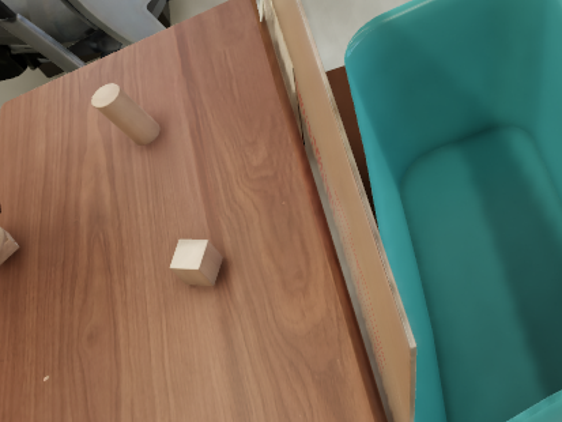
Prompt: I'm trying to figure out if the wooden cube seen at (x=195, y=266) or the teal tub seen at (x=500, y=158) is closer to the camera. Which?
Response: the wooden cube

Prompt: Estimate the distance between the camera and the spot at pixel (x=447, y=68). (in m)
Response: 0.657 metres

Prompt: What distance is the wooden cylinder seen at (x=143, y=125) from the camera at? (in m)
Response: 0.673 metres

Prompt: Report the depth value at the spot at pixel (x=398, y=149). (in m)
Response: 0.696 metres

